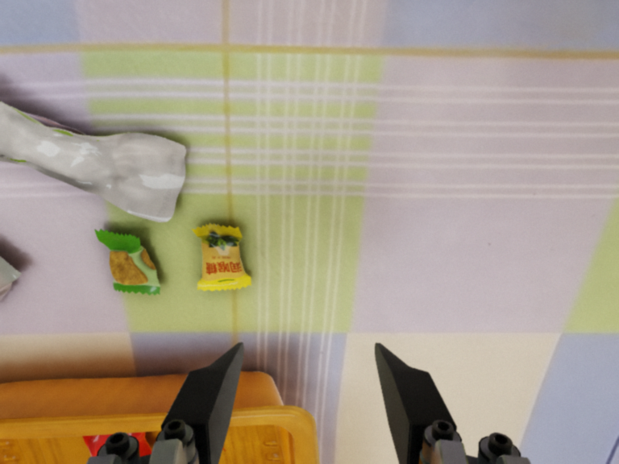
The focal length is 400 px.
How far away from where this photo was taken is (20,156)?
0.185 metres

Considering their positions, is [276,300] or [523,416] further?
[523,416]

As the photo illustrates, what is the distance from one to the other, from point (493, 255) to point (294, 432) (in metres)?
0.151

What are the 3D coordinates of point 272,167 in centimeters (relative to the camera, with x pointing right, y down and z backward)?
(-1.9, -3.4, -21.1)

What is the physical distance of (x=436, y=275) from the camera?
24.1 cm

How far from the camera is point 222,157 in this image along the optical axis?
0.208 meters

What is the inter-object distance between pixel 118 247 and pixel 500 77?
0.216m

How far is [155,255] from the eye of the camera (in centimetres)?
23.3

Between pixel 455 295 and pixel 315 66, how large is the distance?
0.158 meters

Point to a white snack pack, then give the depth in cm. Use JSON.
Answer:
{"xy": [77, 156], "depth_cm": 18.7}

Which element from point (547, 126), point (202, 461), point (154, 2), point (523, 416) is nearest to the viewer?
point (202, 461)

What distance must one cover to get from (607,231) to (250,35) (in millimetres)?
222

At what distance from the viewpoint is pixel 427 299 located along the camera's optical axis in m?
0.248

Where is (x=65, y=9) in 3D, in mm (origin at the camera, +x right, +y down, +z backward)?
(-110, -100, -179)

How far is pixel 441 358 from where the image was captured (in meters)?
0.265

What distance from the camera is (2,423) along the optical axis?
0.205 meters

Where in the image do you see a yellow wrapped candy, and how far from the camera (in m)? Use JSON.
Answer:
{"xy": [230, 271], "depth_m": 0.226}

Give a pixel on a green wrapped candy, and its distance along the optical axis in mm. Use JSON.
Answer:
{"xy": [135, 269], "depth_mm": 217}

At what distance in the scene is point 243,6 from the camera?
0.179 m

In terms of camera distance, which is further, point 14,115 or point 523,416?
point 523,416
